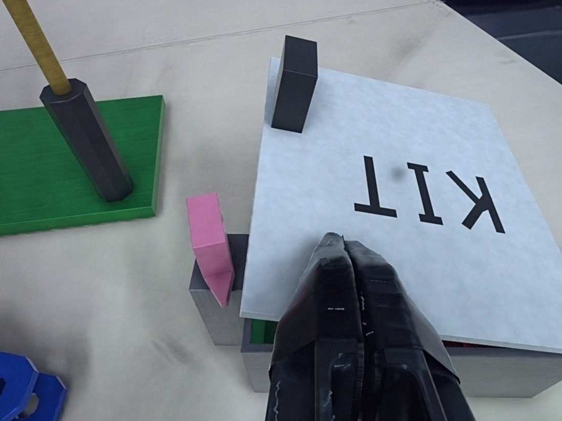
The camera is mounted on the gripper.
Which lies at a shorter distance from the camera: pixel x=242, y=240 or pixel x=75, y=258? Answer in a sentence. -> Pixel x=242, y=240 sits closer.
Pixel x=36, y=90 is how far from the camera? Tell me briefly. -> Looks like 306 mm.
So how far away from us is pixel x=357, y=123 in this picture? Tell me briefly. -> Maybe 159 mm.
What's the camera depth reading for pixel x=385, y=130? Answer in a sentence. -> The camera is 160 mm from pixel x=385, y=130.
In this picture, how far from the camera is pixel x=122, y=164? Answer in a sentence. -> Pixel x=122, y=164 sits about 206 mm away.
